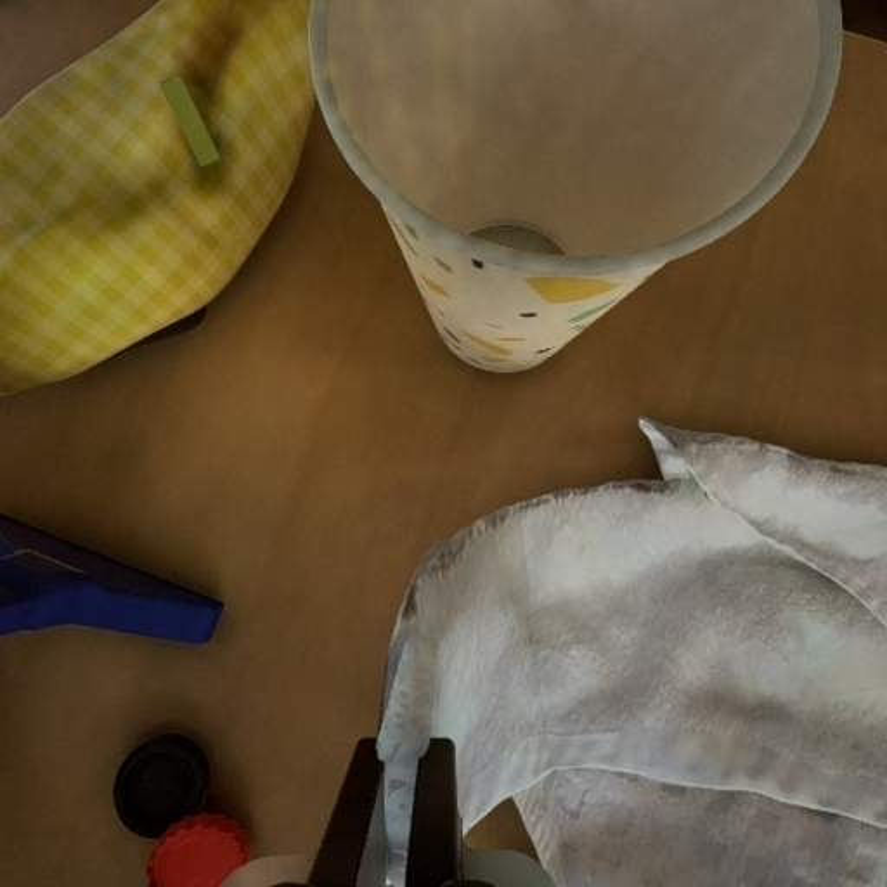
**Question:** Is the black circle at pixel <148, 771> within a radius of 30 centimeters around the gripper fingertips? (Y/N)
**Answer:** Y

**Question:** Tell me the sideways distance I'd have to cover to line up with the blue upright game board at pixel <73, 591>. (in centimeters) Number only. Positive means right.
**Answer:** -11.3

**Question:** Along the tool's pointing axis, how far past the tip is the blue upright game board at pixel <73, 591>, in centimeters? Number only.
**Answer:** 5.3

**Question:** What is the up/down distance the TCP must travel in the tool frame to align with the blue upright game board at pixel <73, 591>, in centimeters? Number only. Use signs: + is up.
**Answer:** +2.9

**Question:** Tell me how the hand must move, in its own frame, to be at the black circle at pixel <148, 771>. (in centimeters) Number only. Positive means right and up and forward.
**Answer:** -9.7, -3.7, +7.6

